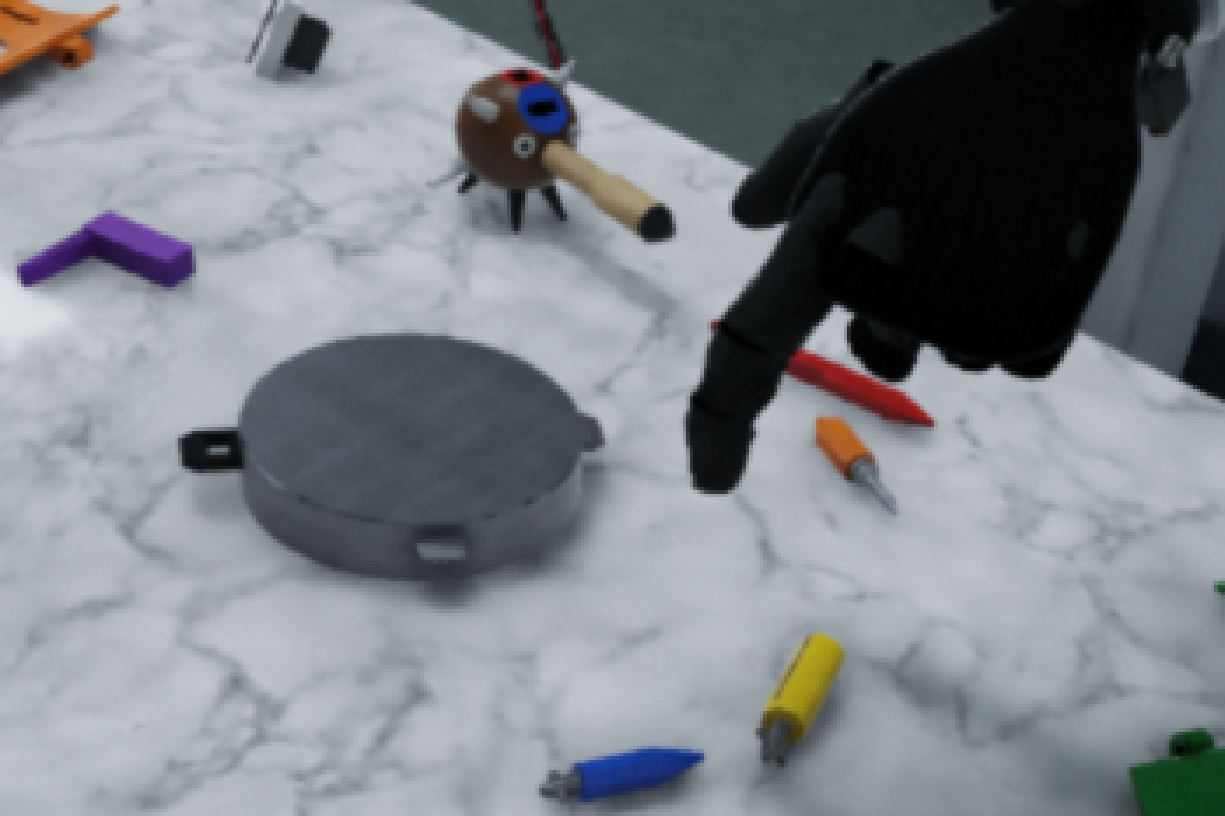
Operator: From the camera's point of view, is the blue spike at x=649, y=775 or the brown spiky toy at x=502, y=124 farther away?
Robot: the brown spiky toy
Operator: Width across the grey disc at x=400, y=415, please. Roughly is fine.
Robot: 15 centimeters
